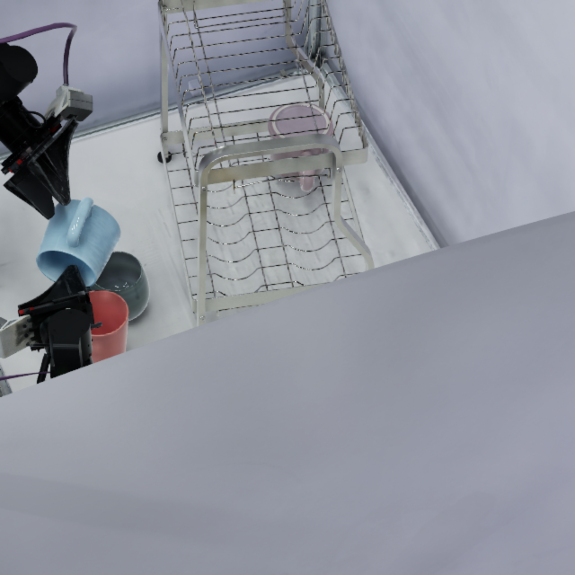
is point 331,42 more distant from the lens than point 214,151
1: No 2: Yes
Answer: 2
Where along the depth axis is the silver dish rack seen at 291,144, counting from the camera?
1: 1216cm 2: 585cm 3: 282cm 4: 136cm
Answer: 3
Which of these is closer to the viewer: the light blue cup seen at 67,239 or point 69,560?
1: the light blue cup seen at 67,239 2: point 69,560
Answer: 2
